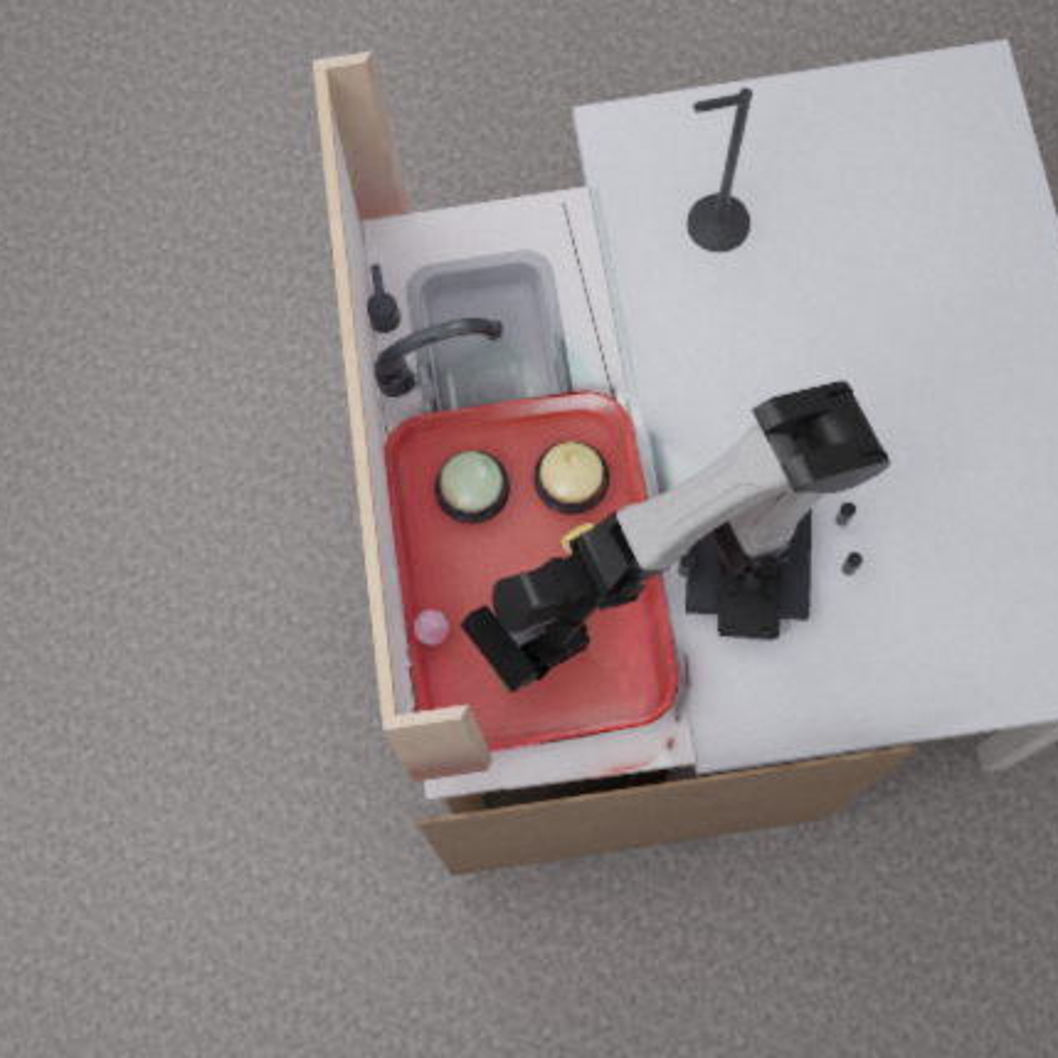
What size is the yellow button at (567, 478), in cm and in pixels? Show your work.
True size ≈ 9.1 cm
Edges: (533, 478), (608, 478)
Size in the image = 608 - 533 = 75 px
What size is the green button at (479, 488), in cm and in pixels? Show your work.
True size ≈ 8.8 cm
Edges: (434, 488), (509, 488)
Size in the image = 509 - 434 = 75 px
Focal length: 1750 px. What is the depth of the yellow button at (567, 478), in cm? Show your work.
Distance = focal length · true size / size in the image = 1750 · 9.1 / 75 = 212.3 cm
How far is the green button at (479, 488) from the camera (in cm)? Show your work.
Distance = focal length · true size / size in the image = 1750 · 8.8 / 75 = 205.3 cm
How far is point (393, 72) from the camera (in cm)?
310.3
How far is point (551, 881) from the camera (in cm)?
266.2
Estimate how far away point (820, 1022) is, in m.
2.58
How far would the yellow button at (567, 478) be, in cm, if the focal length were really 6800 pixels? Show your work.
Distance = focal length · true size / size in the image = 6800 · 9.1 / 75 = 825.1 cm
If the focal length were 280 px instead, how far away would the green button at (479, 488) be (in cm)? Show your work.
Distance = focal length · true size / size in the image = 280 · 8.8 / 75 = 32.9 cm
